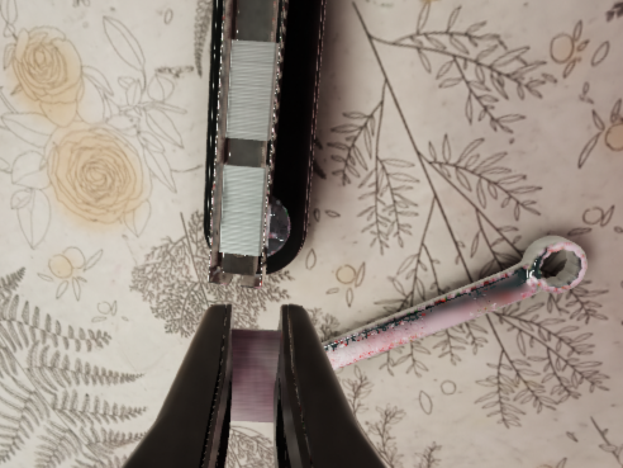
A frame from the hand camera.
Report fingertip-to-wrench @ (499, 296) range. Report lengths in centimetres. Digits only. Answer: 11.4
